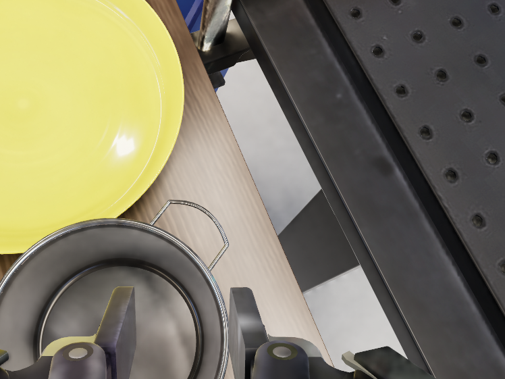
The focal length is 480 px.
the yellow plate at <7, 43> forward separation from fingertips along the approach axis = 16.7 centimetres
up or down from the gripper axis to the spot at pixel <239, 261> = down
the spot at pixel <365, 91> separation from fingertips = 17.3 centimetres
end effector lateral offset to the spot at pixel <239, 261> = right: 3.0 centimetres
